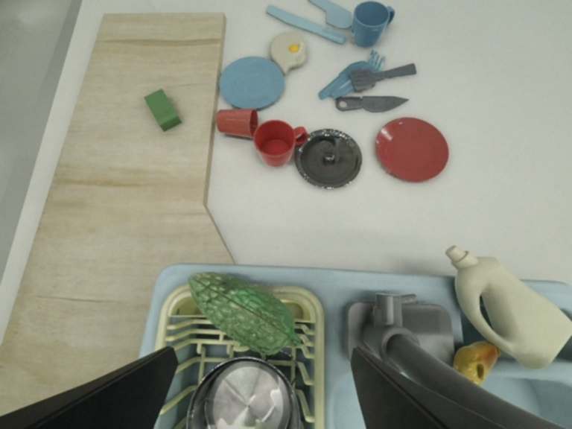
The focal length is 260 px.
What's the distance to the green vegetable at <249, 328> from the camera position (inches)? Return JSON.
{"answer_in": 7.2}
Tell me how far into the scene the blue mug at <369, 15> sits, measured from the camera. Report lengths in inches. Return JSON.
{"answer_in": 17.3}
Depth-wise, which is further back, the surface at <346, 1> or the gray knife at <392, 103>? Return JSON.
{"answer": "surface at <346, 1>"}
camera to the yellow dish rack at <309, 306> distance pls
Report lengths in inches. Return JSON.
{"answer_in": 8.9}
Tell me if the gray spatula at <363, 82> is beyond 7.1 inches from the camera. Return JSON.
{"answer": true}
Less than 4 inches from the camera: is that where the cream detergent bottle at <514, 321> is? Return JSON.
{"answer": false}
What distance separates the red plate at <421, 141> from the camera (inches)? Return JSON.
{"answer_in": 15.2}
